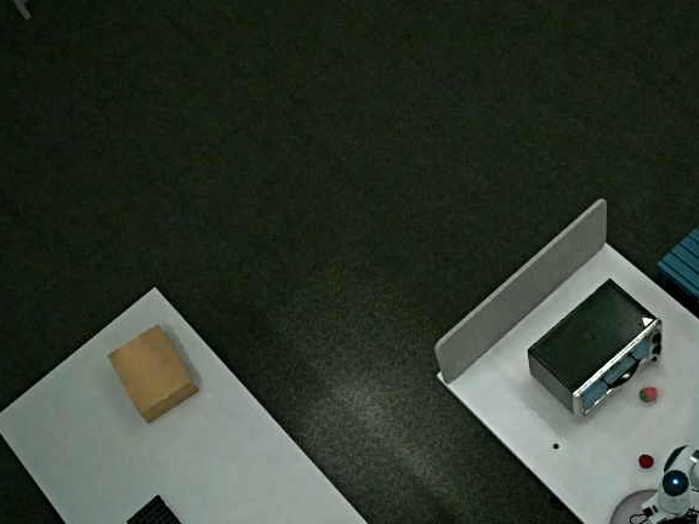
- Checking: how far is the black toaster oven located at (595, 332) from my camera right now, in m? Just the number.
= 3.57
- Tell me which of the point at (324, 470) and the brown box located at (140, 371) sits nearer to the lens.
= brown box located at (140, 371)
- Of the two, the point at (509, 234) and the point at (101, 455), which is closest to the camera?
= point at (101, 455)
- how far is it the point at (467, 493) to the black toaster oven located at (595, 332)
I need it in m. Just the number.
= 0.96
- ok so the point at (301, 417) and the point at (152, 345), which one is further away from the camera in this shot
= point at (301, 417)
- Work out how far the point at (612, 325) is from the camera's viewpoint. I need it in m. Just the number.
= 3.58
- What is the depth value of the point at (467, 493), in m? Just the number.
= 4.21
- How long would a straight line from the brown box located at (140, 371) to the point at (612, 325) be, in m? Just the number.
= 1.55
